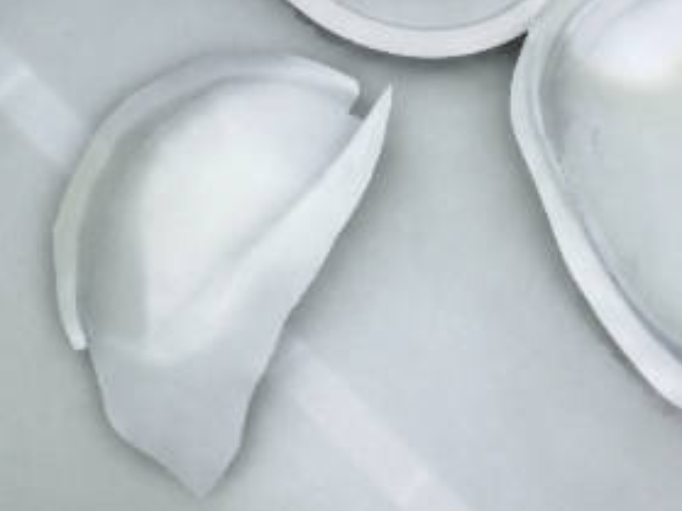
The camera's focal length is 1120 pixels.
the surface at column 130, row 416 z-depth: 416mm
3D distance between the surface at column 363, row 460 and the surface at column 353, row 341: 47mm
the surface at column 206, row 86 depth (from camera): 434mm
